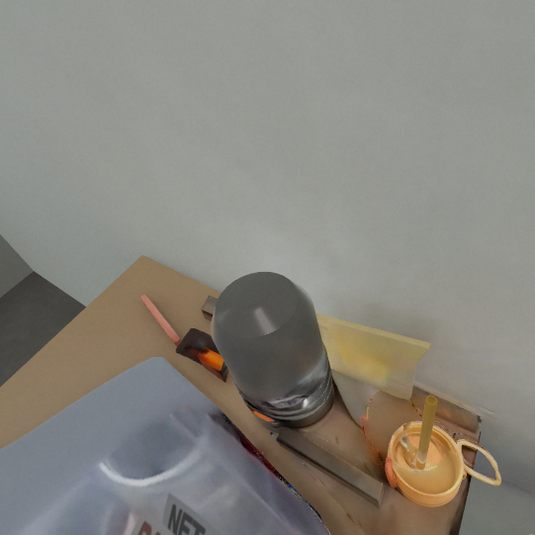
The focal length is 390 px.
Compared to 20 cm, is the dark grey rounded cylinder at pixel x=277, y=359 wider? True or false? False.
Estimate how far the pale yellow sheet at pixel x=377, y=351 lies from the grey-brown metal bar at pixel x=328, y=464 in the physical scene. 12.9 cm.
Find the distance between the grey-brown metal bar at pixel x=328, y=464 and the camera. 41.1 cm.
